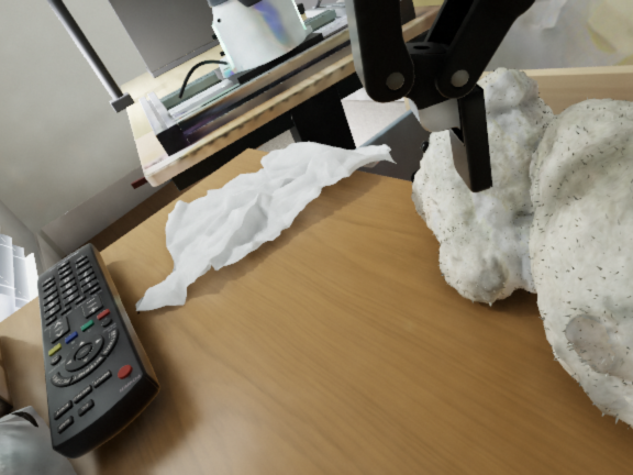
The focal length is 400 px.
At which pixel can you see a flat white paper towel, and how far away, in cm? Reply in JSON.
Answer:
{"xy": [263, 214], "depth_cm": 31.3}

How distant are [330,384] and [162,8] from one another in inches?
55.44

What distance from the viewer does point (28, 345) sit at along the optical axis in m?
0.302

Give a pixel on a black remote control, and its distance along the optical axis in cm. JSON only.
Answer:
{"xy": [91, 366], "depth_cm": 20.9}

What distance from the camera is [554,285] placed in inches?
5.20

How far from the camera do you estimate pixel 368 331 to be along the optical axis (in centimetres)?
19.8

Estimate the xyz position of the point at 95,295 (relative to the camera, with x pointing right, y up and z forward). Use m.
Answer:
(-0.150, -0.039, 0.269)

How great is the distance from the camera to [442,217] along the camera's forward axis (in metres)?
0.195

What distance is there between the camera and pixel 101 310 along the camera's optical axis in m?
0.251

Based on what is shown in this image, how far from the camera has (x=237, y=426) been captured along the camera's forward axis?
0.602ft

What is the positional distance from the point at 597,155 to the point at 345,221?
160mm

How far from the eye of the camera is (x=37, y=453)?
194 mm

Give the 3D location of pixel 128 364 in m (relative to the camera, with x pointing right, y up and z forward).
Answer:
(-0.096, -0.064, 0.202)

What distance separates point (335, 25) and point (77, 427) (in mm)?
768

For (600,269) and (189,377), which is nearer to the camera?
(600,269)

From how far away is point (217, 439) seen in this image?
0.182m

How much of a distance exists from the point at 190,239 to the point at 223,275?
70 millimetres

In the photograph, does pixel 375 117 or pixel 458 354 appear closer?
pixel 458 354

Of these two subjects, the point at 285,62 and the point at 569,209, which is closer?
the point at 569,209
